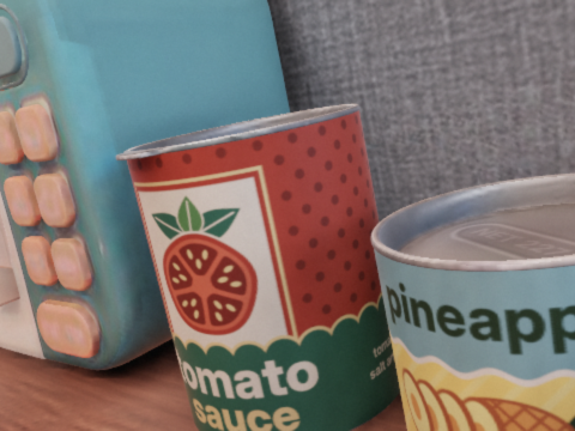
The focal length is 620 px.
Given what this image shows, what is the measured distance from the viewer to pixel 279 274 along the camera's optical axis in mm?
148

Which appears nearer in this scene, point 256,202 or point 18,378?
point 256,202

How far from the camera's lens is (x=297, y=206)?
0.481 feet

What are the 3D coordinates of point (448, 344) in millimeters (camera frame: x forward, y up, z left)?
(107, -23, -28)

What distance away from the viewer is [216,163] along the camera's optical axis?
14.3cm

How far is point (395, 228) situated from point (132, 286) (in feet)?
0.325

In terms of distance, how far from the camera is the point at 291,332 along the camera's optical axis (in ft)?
0.496

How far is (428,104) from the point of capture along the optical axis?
225mm

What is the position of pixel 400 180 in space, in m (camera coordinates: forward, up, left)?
(0.243, 0.014, -0.045)

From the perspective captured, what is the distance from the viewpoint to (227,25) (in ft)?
0.772

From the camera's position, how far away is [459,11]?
207mm

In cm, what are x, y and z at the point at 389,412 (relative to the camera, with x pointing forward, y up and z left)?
(16.5, -5.3, -2.8)

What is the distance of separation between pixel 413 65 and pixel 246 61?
0.065 m

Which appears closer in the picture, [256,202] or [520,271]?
[520,271]

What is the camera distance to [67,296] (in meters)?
0.223

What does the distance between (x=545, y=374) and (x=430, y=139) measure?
142mm

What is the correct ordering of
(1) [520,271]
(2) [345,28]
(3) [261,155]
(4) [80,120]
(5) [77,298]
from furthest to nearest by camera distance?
1. (2) [345,28]
2. (5) [77,298]
3. (4) [80,120]
4. (3) [261,155]
5. (1) [520,271]

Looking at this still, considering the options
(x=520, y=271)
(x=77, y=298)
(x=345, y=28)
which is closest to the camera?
(x=520, y=271)

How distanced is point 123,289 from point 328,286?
0.266 feet

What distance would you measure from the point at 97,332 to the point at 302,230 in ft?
0.340

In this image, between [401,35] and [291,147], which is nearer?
[291,147]

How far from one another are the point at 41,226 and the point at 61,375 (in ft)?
0.196

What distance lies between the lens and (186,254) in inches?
6.00
